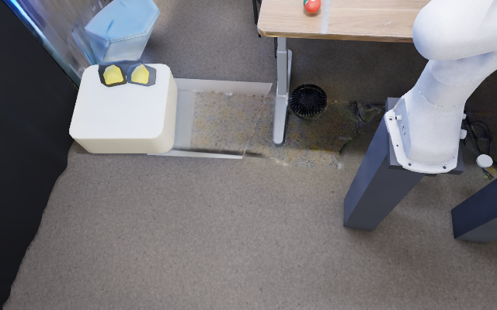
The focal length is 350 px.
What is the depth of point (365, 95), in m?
2.00
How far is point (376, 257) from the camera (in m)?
1.61
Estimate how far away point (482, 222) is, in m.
1.38
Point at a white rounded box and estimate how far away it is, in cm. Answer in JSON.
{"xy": [113, 101], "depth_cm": 191.6}
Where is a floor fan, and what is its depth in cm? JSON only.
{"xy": [306, 109], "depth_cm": 190.5}
